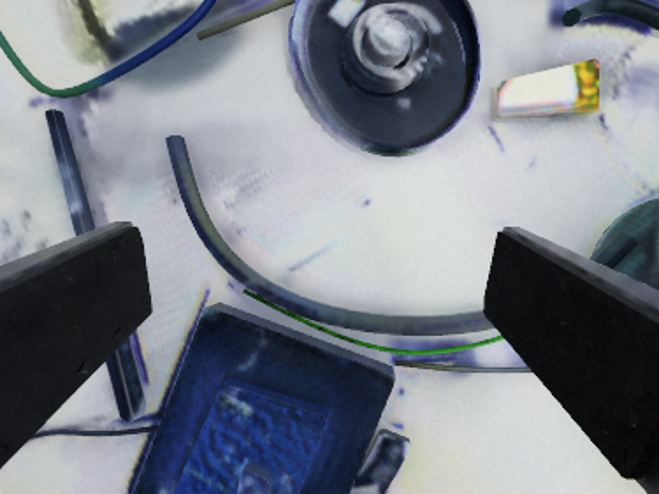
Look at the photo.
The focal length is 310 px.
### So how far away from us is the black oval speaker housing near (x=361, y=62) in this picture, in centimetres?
13.1 cm.

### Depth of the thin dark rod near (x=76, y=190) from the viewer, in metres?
Somewhere near 0.150 m.

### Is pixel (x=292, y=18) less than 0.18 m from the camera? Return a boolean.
True

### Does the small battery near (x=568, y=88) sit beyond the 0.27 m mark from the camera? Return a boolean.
False

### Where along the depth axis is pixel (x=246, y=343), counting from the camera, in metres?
Its depth is about 0.136 m.

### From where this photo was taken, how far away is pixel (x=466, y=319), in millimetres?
Roughly 128 mm.

